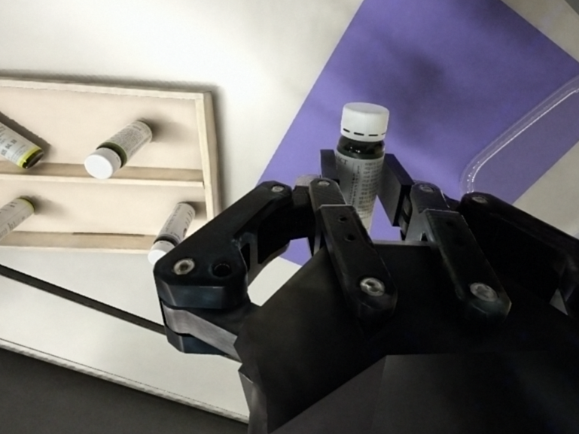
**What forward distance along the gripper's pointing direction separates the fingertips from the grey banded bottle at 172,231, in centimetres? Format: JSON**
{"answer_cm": 8.5}

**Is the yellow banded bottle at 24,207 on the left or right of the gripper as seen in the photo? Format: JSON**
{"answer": "left"}

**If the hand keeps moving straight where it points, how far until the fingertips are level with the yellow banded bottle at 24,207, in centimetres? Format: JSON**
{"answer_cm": 12.1}

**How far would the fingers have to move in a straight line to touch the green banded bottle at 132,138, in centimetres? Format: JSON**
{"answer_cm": 19.9}

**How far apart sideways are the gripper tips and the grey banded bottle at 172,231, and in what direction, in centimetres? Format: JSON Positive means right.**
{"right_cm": -15.0}

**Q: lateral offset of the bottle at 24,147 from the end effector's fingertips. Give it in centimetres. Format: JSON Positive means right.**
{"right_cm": -28.6}

